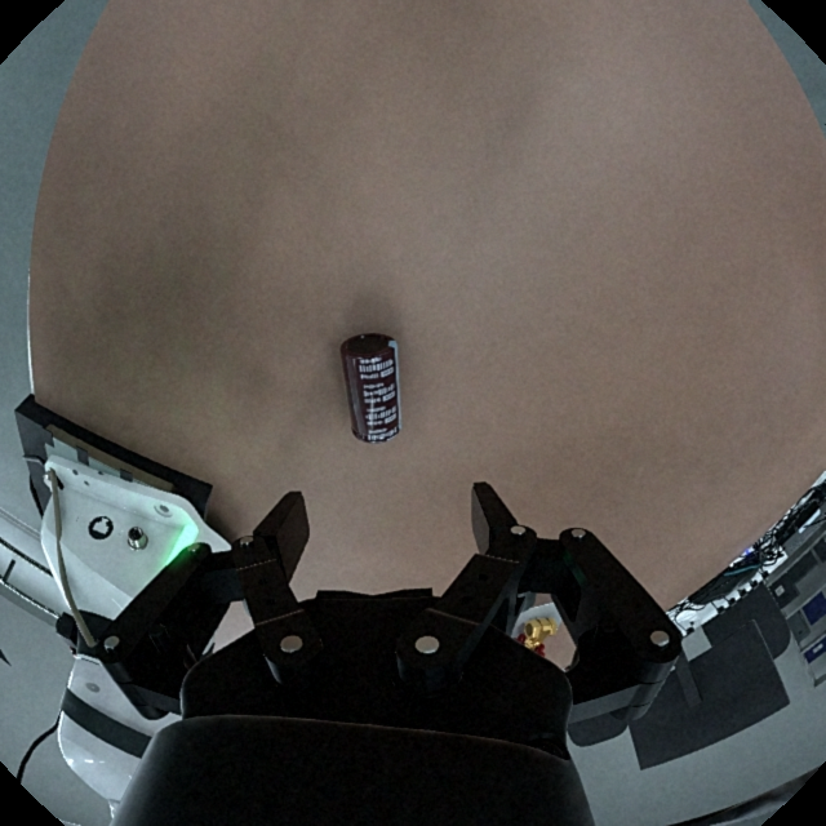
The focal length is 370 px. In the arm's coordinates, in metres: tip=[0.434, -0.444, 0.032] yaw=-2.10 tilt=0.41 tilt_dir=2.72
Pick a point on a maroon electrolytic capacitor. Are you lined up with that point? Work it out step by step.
Maroon electrolytic capacitor: pixel (369, 374)
Going straight down, the gripper lands at: (384, 414)
Offset right in the picture ~ -0.005 m
Offset up in the picture ~ 0.028 m
Picture right, in the arm's axes = (cos(yaw), sin(yaw)) = (cos(-2.10), sin(-2.10)) = (-0.505, -0.863)
Picture up, in the arm's axes = (-sin(yaw), cos(yaw)) = (0.863, -0.505)
Move = offset right * picture right + offset up * picture up = -0.005 * (-0.505, -0.863) + 0.028 * (0.863, -0.505) = (0.027, -0.010) m
New position = tip + move = (0.434, -0.444) + (0.027, -0.010) = (0.461, -0.454) m
Distance to move = sqrt(0.027**2 + (-0.010)**2) = 0.029 m
Lined up (within 0.02 m)? 0.029 >= 0.02, so no
